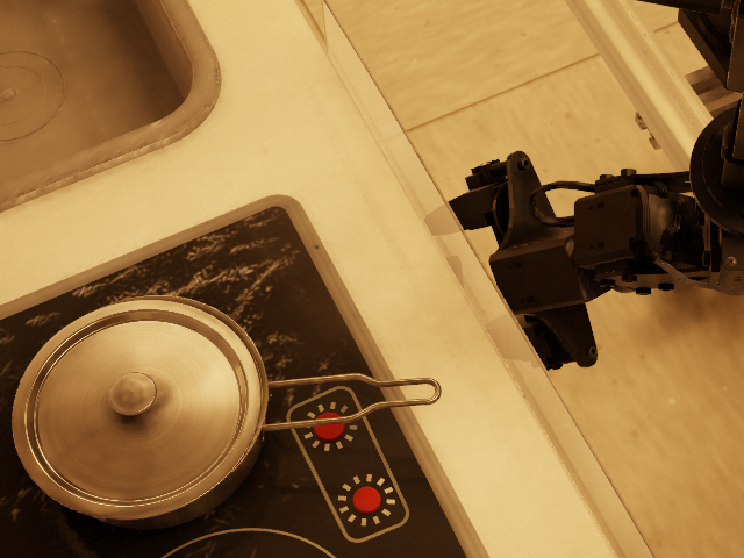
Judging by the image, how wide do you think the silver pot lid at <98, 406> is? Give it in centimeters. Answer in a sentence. The real width of the silver pot lid at <98, 406> is roughly 9.9 cm.
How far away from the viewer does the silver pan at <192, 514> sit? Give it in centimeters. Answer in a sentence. In camera coordinates, the silver pan at <192, 514> has a depth of 66.2 cm.
